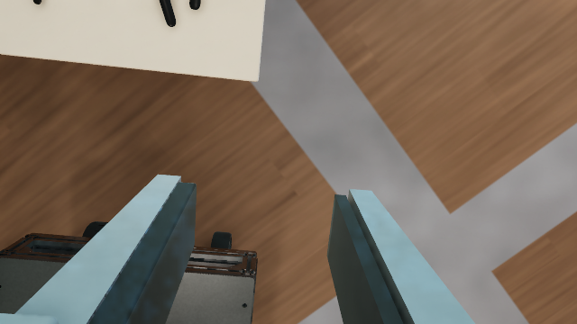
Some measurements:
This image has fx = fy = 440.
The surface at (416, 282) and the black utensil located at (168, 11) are 43.4cm apart.
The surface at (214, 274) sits 86.5cm from the camera.
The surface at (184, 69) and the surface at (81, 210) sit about 93.2cm from each other.
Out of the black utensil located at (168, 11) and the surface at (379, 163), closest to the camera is the black utensil located at (168, 11).
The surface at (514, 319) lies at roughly 133.0cm from the camera.
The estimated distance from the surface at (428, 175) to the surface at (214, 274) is 68.1cm.
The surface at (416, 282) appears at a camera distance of 5.1cm.
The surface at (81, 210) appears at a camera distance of 122.2cm.
